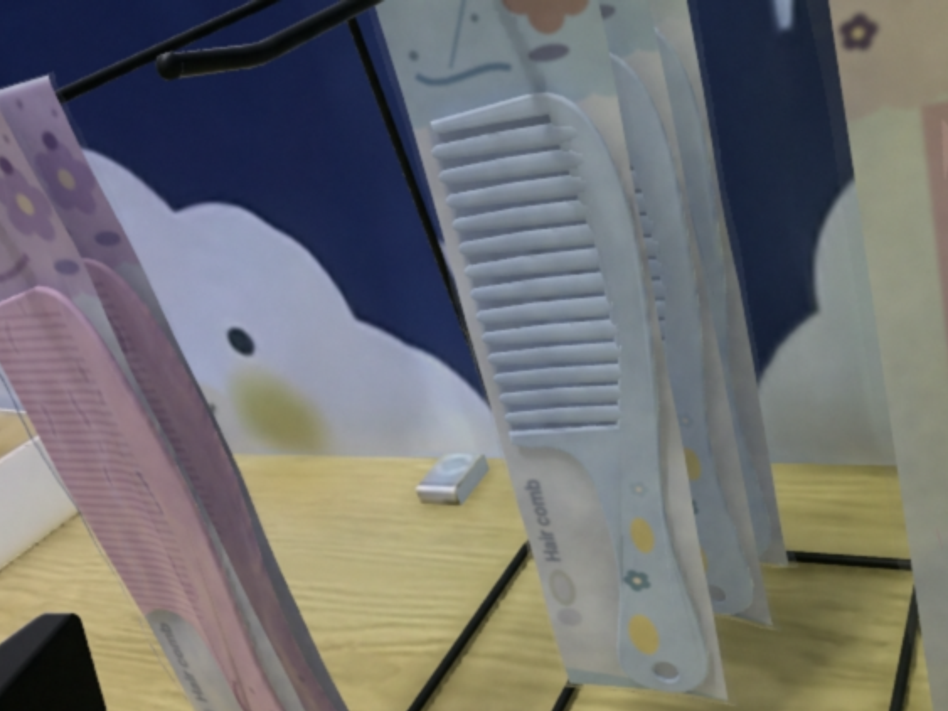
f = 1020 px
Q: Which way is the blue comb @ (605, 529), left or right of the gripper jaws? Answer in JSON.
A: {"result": "right"}
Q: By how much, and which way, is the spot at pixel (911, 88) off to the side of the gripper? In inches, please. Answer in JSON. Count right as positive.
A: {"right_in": 3}
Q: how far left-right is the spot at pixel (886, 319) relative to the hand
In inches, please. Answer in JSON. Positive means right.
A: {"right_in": 3}
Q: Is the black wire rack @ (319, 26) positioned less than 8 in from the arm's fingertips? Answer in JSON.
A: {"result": true}
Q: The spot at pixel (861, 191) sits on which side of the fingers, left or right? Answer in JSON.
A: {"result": "right"}
